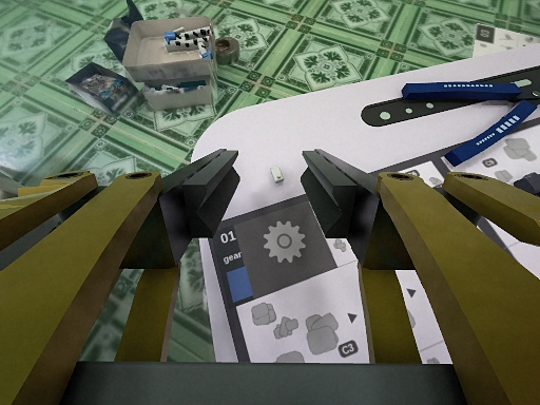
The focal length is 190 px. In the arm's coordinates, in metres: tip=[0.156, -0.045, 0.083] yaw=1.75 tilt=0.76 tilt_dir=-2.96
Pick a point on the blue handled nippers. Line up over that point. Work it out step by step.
Blue handled nippers: at (432, 91)
Where the gripper would land: (270, 182)
Gap right in the image ~ 0.141 m
Gap up in the image ~ 0.083 m
Image right, in the arm's axes = (cos(yaw), sin(yaw)) = (cos(1.75), sin(1.75)) = (-0.178, 0.984)
Image up, in the arm's axes = (-sin(yaw), cos(yaw)) = (-0.984, -0.178)
Move = gap right * image right + gap up * image up = 0.141 * (-0.178, 0.984) + 0.083 * (-0.984, -0.178) = (-0.107, 0.124) m
New position = tip + move = (0.156, -0.045) + (-0.107, 0.124) = (0.049, 0.079) m
Length of the move = sqrt((-0.107)**2 + 0.124**2) = 0.164 m
Already lined up (within 0.02 m)? 0.164 >= 0.02, so no
